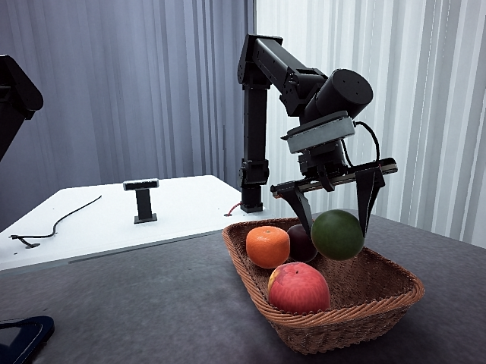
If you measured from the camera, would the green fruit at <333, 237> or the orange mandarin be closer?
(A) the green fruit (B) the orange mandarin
(A) the green fruit
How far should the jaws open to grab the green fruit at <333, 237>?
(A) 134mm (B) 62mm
(B) 62mm
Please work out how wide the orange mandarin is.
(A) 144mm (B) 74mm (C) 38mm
(B) 74mm
